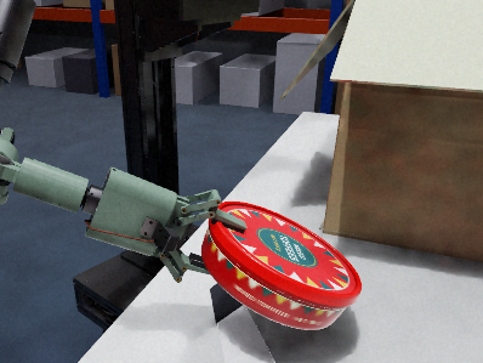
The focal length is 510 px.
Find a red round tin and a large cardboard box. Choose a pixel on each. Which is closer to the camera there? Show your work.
Red round tin: at (217, 265), depth ≈ 67.7 cm
Large cardboard box: at (420, 120), depth ≈ 91.4 cm
Compare the depths: 67.7 < 91.4
Closer to the camera: red round tin
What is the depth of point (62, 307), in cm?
212.2
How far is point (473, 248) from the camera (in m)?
0.984
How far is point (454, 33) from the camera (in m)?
0.756
